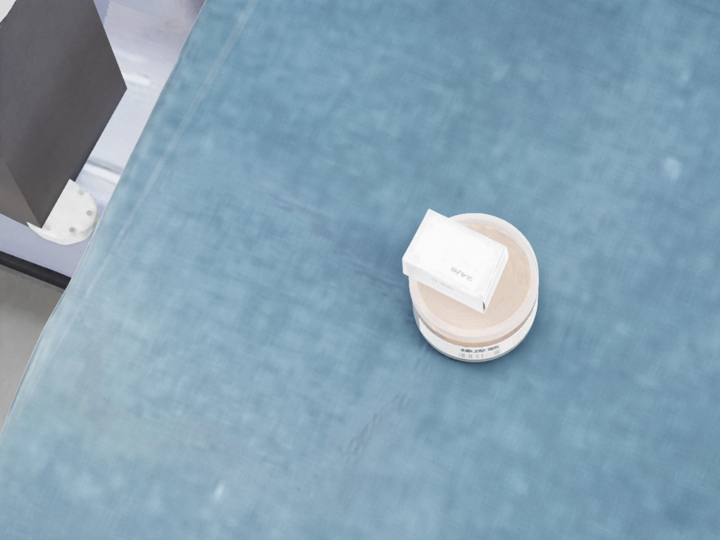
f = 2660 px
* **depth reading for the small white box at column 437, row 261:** 1.67 meters
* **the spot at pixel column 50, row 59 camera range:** 1.97 meters
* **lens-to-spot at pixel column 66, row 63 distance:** 2.00 meters
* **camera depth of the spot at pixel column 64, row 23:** 1.96 meters
